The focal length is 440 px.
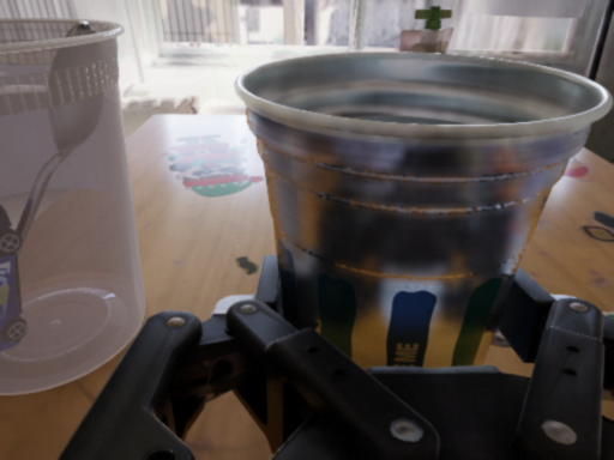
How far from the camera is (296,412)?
9.9 cm

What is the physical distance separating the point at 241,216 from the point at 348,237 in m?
0.234

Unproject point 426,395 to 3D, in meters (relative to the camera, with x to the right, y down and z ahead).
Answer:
(0.024, 0.034, 0.089)

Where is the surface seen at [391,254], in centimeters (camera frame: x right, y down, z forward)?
(2.0, 0.6, 10.2)

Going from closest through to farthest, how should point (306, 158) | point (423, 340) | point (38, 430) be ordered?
point (306, 158) < point (423, 340) < point (38, 430)

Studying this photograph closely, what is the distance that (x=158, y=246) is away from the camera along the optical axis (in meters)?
0.291

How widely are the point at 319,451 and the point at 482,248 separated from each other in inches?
2.29

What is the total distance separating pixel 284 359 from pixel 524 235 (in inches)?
2.64

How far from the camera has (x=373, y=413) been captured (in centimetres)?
7.5

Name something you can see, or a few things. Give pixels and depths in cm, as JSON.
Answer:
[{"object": "silver cup", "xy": [405, 198], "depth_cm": 9.2}]

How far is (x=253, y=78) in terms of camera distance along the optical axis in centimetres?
13.1

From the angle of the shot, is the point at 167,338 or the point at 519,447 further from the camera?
the point at 167,338

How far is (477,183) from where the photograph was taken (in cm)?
9.0

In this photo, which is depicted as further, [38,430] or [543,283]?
[543,283]

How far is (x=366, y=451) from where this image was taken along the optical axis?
0.236ft

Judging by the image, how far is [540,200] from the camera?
10.5 cm

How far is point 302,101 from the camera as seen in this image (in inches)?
6.05

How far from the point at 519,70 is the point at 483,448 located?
0.382ft
